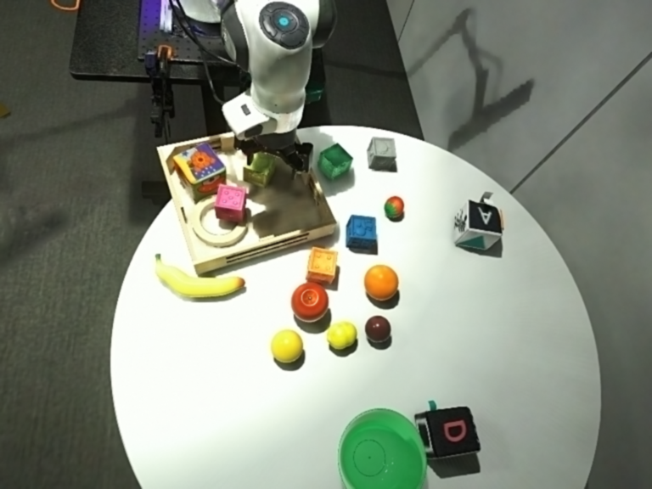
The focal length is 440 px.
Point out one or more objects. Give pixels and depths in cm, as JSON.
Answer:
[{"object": "pink block", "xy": [224, 209], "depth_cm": 86.5}, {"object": "yellow banana", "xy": [197, 290], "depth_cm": 81.8}, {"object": "colourful number cube", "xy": [192, 170], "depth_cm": 86.7}, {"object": "patterned cube", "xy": [480, 233], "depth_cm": 93.1}]

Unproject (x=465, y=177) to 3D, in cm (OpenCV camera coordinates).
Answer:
(34.5, -16.5, 108.3)

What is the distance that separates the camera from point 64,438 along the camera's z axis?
1.326 m

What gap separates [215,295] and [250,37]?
45.6 cm

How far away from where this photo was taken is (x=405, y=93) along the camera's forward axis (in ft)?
7.220

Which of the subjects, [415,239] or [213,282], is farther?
[415,239]

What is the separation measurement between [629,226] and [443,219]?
0.430m

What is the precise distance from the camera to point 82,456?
1314 mm

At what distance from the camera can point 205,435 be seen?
29.50 inches

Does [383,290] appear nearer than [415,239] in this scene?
Yes

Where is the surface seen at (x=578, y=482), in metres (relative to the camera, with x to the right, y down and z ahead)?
(0.472, 0.445, 0.820)

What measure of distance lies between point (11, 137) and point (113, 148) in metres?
0.383

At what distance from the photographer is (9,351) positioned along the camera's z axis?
1.405 meters

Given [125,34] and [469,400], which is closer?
[469,400]

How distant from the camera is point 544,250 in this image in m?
1.030

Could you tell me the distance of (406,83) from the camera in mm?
2234

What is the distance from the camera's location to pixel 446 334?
0.900m

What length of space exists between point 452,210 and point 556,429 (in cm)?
49.9
